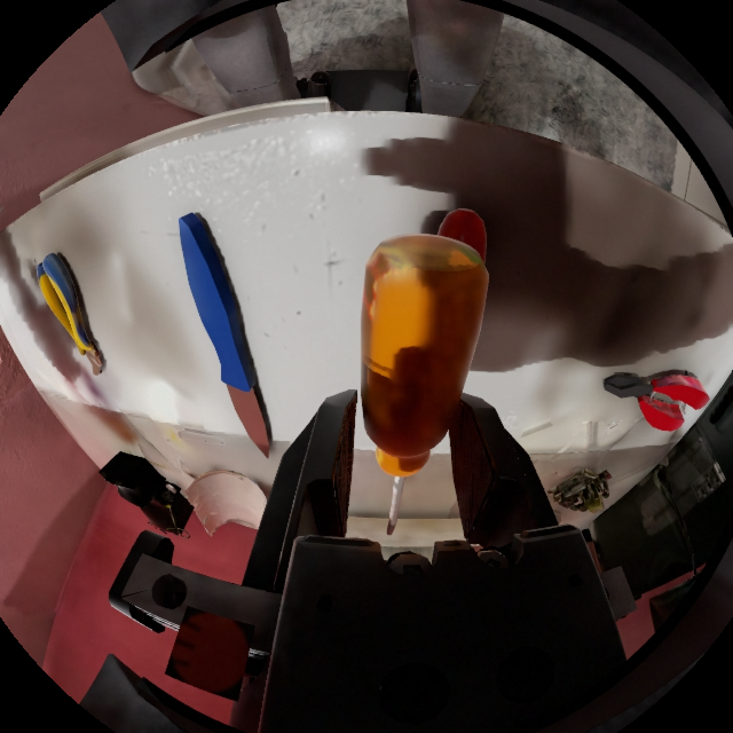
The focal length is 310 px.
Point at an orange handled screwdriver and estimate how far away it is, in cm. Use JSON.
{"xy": [443, 291], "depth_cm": 5.3}
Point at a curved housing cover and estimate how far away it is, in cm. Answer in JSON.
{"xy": [247, 507], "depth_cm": 34.7}
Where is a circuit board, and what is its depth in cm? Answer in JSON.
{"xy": [576, 483], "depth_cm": 25.4}
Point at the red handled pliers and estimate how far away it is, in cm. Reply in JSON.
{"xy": [633, 386], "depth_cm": 15.7}
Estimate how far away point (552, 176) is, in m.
0.101
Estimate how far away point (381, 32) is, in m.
0.490
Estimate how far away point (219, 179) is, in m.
0.115
